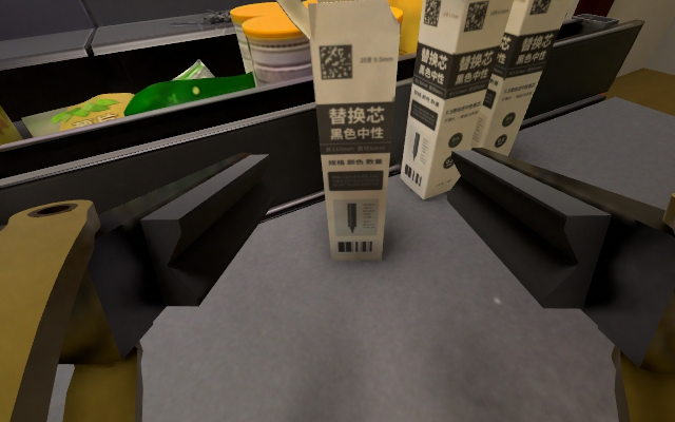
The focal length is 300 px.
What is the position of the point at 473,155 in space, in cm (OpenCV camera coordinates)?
(4.7, -1.9, 10.6)

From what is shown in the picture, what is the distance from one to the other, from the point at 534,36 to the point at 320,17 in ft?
0.697

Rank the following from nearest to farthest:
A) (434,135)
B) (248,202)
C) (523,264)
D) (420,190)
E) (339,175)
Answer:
(523,264)
(248,202)
(339,175)
(434,135)
(420,190)

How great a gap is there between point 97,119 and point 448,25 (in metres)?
0.464

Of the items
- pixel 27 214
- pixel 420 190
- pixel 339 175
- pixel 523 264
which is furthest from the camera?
pixel 420 190

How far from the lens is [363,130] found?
0.184 m

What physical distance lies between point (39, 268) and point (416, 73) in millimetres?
290

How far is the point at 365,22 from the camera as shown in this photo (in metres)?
0.146

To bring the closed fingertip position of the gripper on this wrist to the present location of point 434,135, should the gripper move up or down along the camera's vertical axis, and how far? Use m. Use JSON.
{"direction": "up", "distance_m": 0.052}

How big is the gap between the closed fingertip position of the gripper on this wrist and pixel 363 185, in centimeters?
8.4

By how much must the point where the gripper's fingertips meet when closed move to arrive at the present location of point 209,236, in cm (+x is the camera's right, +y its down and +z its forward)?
(-4.2, 2.3, -5.3)

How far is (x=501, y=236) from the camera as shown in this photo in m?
0.080

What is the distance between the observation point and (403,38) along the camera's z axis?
414 mm

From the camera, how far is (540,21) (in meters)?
0.248

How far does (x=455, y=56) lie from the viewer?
226mm

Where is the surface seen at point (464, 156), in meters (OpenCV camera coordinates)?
(0.044, -0.019, 0.105)

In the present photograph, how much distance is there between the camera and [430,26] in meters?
0.237

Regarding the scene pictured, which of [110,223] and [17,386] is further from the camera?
[110,223]

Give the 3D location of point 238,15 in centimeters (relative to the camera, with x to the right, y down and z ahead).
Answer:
(-13.6, -26.9, 41.7)

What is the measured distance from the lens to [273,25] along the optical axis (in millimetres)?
356

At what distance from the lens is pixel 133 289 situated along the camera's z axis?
5.6 centimetres

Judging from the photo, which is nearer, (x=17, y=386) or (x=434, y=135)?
(x=17, y=386)

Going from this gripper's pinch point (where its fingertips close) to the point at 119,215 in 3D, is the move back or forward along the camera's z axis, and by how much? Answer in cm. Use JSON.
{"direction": "back", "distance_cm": 7.2}

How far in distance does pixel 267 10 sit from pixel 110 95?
285 mm

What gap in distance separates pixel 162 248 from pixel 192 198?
14 millimetres

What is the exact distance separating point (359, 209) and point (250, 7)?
0.406 metres

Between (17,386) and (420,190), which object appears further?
(420,190)
